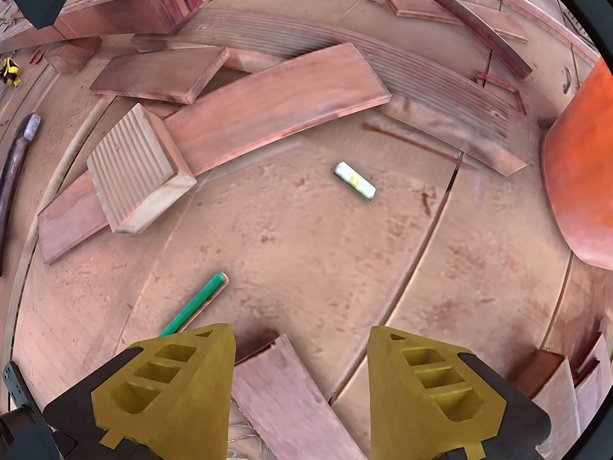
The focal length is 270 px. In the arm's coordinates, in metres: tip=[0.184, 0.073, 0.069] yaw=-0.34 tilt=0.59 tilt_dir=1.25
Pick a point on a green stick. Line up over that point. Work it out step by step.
Green stick: at (185, 315)
Where the gripper would land: (306, 300)
Error right in the picture ≈ -0.101 m
Error up in the picture ≈ -0.018 m
Picture right, in the arm's axes = (cos(yaw), sin(yaw)) = (cos(-0.34), sin(-0.34)) = (0.943, -0.333)
Picture up, in the arm's axes = (-sin(yaw), cos(yaw)) = (0.333, 0.943)
Move = error right · picture right + error up · picture up = -0.101 · (0.943, -0.333) + (-0.018) · (0.333, 0.943) = (-0.101, 0.017) m
Goal = tip + move = (0.184, 0.073) + (-0.101, 0.017) = (0.083, 0.090) m
Length of the move = √((-0.101)² + 0.017²) = 0.102 m
Lined up before the move (within 0.02 m)? 0.102 ≥ 0.02, so no
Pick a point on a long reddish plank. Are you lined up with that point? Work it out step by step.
Long reddish plank: at (248, 110)
Where the gripper would land: (306, 300)
Error right in the picture ≈ -0.048 m
Error up in the picture ≈ 0.145 m
Picture right, in the arm's axes = (cos(yaw), sin(yaw)) = (cos(-0.34), sin(-0.34)) = (0.943, -0.333)
Picture up, in the arm's axes = (-sin(yaw), cos(yaw)) = (0.333, 0.943)
Move = error right · picture right + error up · picture up = -0.048 · (0.943, -0.333) + 0.145 · (0.333, 0.943) = (0.003, 0.153) m
Goal = tip + move = (0.184, 0.073) + (0.003, 0.153) = (0.187, 0.226) m
Length of the move = √(0.003² + 0.153²) = 0.153 m
Lined up (within 0.02 m)? 0.153 ≥ 0.02, so no
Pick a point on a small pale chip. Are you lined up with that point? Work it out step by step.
Small pale chip: at (359, 187)
Where the gripper would land: (306, 300)
Error right in the picture ≈ 0.042 m
Error up in the picture ≈ 0.092 m
Picture right, in the arm's axes = (cos(yaw), sin(yaw)) = (cos(-0.34), sin(-0.34)) = (0.943, -0.333)
Picture up, in the arm's axes = (-sin(yaw), cos(yaw)) = (0.333, 0.943)
Move = error right · picture right + error up · picture up = 0.042 · (0.943, -0.333) + 0.092 · (0.333, 0.943) = (0.070, 0.073) m
Goal = tip + move = (0.184, 0.073) + (0.070, 0.073) = (0.254, 0.146) m
Length of the move = √(0.070² + 0.073²) = 0.101 m
Lined up (within 0.02 m)? 0.101 ≥ 0.02, so no
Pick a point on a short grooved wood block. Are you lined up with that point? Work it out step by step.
Short grooved wood block: at (136, 162)
Where the gripper would land: (306, 300)
Error right in the picture ≈ -0.122 m
Error up in the picture ≈ 0.094 m
Picture right, in the arm's axes = (cos(yaw), sin(yaw)) = (cos(-0.34), sin(-0.34)) = (0.943, -0.333)
Picture up, in the arm's axes = (-sin(yaw), cos(yaw)) = (0.333, 0.943)
Move = error right · picture right + error up · picture up = -0.122 · (0.943, -0.333) + 0.094 · (0.333, 0.943) = (-0.084, 0.129) m
Goal = tip + move = (0.184, 0.073) + (-0.084, 0.129) = (0.100, 0.202) m
Length of the move = √((-0.084)² + 0.129²) = 0.154 m
Lined up (within 0.02 m)? 0.154 ≥ 0.02, so no
